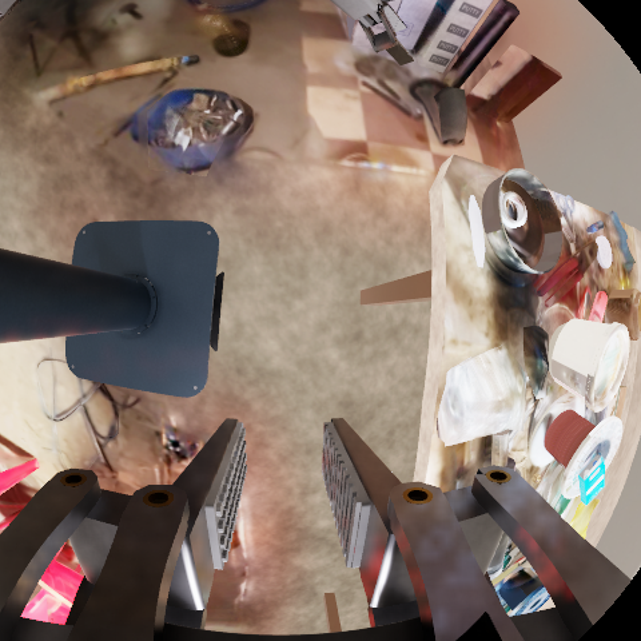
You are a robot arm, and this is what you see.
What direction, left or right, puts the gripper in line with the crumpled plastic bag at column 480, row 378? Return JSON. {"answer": "right"}
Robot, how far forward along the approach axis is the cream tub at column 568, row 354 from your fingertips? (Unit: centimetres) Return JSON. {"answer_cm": 15.2}
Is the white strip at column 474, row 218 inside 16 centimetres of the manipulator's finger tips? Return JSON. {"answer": false}
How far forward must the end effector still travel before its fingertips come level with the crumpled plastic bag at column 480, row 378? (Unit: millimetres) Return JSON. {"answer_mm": 159}
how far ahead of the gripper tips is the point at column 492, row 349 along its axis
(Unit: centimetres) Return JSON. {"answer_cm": 19.2}
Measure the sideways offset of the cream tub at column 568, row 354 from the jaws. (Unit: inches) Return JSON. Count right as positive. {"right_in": 14.4}
